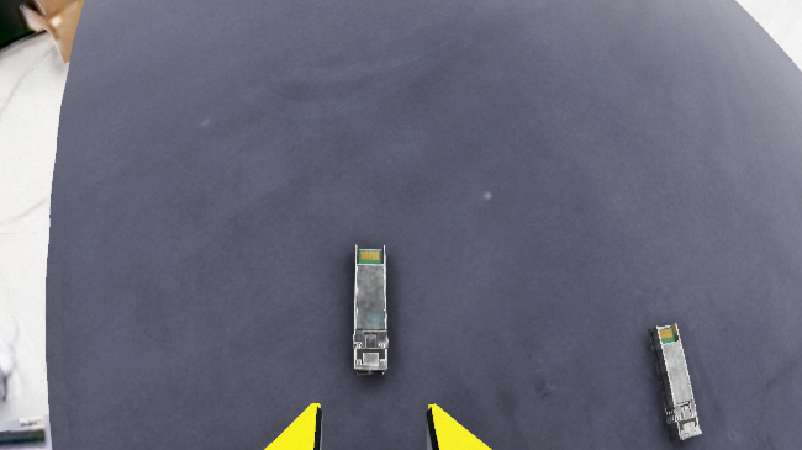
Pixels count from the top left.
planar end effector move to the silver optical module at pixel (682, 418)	5.7 inches right and 1.1 inches down
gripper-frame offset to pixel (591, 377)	3.9 inches right, 0.6 inches down and 1.8 inches forward
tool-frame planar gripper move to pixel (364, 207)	0.1 inches left and 1.9 inches up
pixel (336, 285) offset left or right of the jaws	0.6 inches left
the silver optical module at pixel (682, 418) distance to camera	6.4 inches
